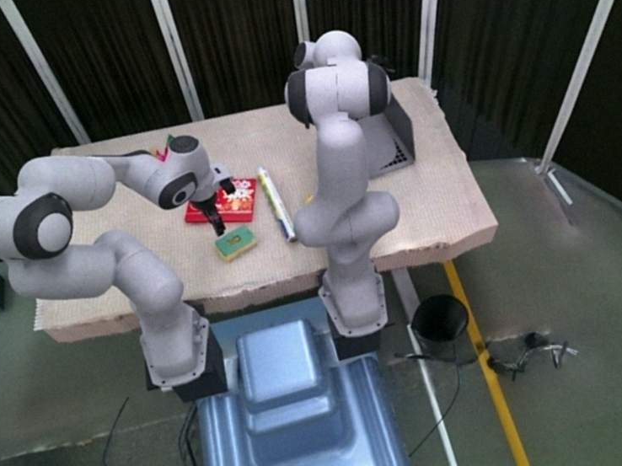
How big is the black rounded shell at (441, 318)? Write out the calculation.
True span ≈ 23.7 cm
Edges: (418, 344), (459, 300)
Span in pixels = sqrt((459 - 418)^2 + (344 - 300)^2) = 60 px
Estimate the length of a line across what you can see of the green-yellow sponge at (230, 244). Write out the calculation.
True span ≈ 11.0 cm
Edges: (218, 252), (250, 233)
Span in pixels = sqrt((250 - 218)^2 + (252 - 233)^2) = 37 px
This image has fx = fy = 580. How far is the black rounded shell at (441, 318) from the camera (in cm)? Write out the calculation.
Depth = focal length * true span / span in pixels = 580 * 23.7 / 60 = 229.1 cm
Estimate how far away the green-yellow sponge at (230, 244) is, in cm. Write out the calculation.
Depth = focal length * true span / span in pixels = 580 * 11.0 / 37 = 172.4 cm
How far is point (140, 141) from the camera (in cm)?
205.8
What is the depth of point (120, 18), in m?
2.007
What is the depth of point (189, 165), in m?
1.382
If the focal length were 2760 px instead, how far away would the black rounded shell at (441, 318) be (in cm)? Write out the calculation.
Depth = focal length * true span / span in pixels = 2760 * 23.7 / 60 = 1090.2 cm
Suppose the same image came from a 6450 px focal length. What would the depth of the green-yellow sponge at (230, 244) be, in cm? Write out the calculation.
Depth = focal length * true span / span in pixels = 6450 * 11.0 / 37 = 1917.6 cm
